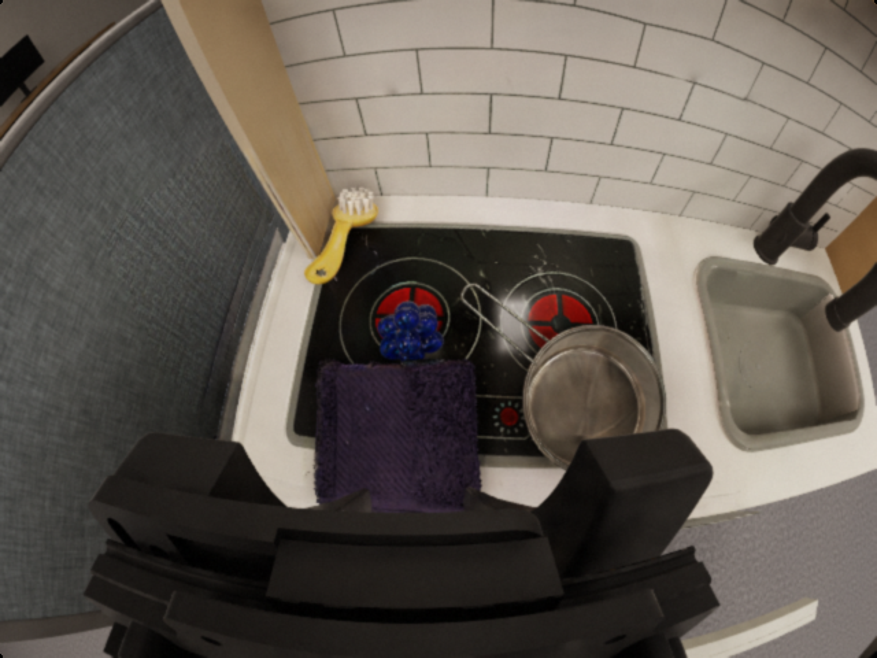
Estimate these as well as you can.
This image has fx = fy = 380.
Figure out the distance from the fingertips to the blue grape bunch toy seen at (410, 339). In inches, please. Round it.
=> 5 in
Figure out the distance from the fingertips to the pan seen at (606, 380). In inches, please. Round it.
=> 7 in
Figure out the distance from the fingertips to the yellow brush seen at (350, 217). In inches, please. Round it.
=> 9 in
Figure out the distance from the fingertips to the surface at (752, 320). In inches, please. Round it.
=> 17 in
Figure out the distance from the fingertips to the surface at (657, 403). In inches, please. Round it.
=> 7 in
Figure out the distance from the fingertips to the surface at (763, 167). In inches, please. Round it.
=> 15 in
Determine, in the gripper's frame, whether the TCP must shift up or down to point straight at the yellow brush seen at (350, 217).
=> up
